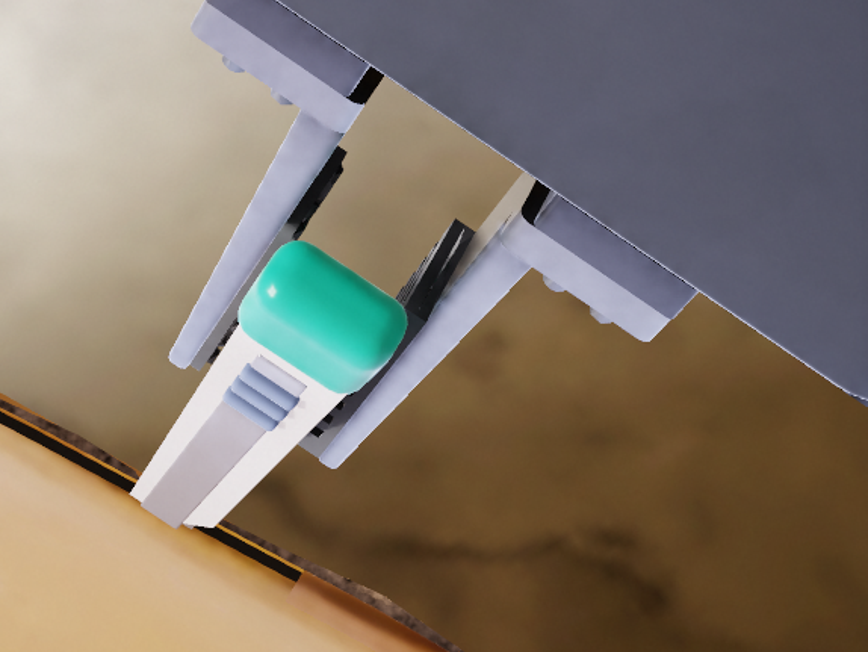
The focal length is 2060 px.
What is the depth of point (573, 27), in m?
0.257
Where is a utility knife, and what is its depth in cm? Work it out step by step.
Pixel: (279, 407)
Edges: (183, 410), (271, 468)
Apparent size = √((271 − 183)² + (468 − 410)²) = 105 px
Physical size ≈ 1.8 cm
Distance = focal length × physical size ÷ apparent size = 2060 × 1.8 ÷ 105 = 35.3 cm
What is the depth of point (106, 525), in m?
0.431
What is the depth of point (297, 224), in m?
0.308
